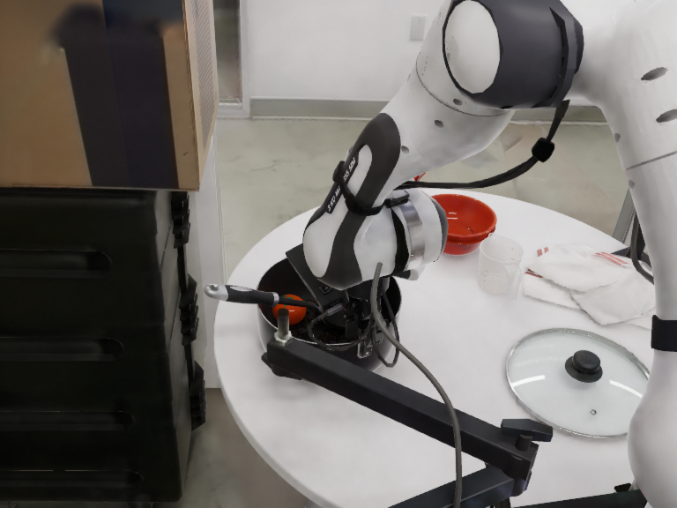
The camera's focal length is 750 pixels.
From the camera's viewpoint, is the glass pot lid at <585, 364> closer in than the clear plastic cup at <506, 259>? Reply YES or NO.
YES.
Give the depth of the black serving spoon at <246, 297> relative to the camera. Report lengths in meters. Leave out the unit.
1.18
How far is the spot at <235, 311> from me, looking through this camera in meters? Leave out the unit.
1.36
